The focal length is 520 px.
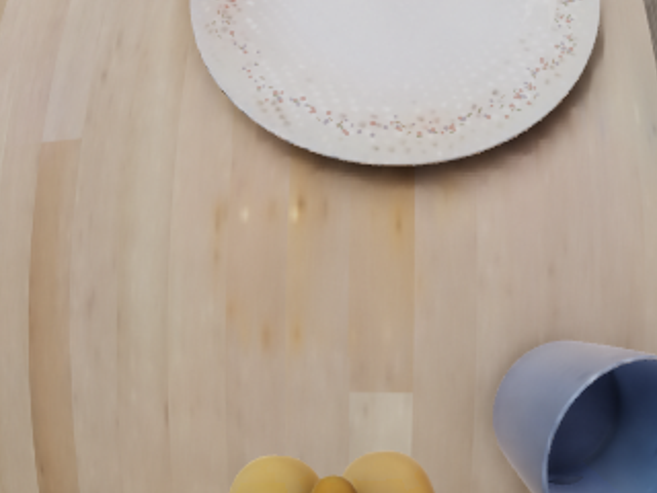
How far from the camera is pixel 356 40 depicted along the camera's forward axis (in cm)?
29.3

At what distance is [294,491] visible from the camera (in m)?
0.091

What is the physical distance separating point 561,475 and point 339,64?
0.269m

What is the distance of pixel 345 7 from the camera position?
0.296 m

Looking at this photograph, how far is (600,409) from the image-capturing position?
255mm

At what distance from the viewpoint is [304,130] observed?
27.6 cm

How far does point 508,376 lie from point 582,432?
62 millimetres

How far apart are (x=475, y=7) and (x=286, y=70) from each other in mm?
124

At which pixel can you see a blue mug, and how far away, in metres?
(575, 454), 0.254 metres

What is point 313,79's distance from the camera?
288 millimetres

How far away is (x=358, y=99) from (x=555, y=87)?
11.3 cm

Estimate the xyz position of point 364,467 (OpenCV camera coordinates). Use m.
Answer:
(0.006, 0.042, 0.092)

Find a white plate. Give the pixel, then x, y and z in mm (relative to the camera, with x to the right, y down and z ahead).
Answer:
(465, 38), at (81, -127, 287)

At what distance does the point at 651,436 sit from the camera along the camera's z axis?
21.0 cm

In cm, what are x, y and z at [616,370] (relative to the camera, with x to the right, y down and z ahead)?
(15.7, 6.8, 24.6)

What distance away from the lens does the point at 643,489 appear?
19.1cm

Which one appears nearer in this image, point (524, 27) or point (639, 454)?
point (639, 454)
